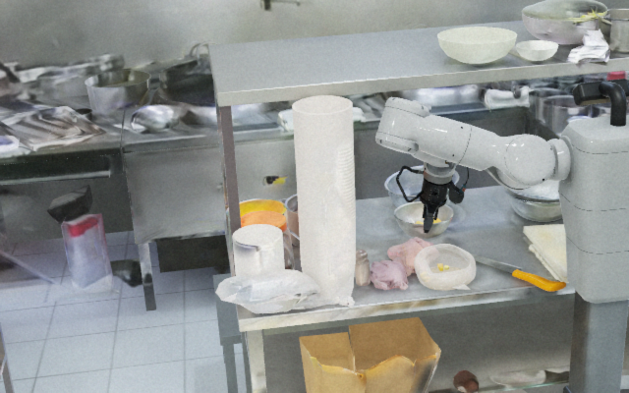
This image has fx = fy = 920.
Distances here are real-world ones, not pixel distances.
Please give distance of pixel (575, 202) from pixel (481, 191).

3.2 feet.

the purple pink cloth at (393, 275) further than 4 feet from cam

Yes.

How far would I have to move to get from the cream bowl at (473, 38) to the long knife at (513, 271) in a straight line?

2.1 feet.

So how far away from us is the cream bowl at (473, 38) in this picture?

8.2 feet.

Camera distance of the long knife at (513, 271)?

8.1 feet.

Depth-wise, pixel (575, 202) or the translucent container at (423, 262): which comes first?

Pixel (575, 202).

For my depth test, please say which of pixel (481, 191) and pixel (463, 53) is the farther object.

Pixel (481, 191).

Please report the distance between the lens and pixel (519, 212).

9.2 feet.

